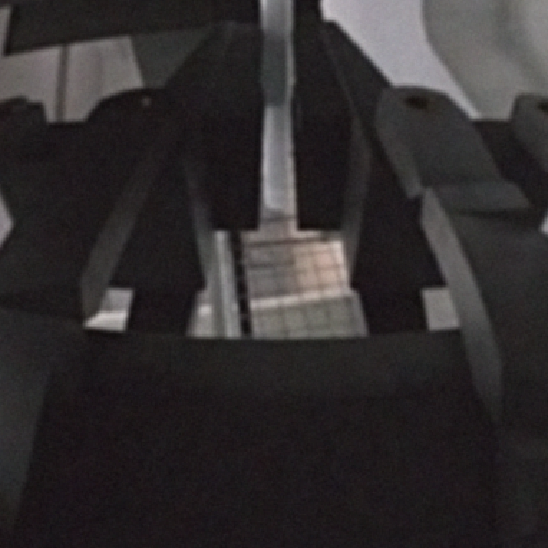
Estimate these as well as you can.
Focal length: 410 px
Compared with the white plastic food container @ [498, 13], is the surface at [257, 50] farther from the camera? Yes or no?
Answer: no
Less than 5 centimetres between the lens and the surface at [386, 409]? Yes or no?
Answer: yes
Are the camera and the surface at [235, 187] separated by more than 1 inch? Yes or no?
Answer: yes
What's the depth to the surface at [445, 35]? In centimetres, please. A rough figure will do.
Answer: 19 centimetres
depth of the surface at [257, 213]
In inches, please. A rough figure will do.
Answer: 3 inches
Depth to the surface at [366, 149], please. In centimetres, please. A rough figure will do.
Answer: 5 centimetres
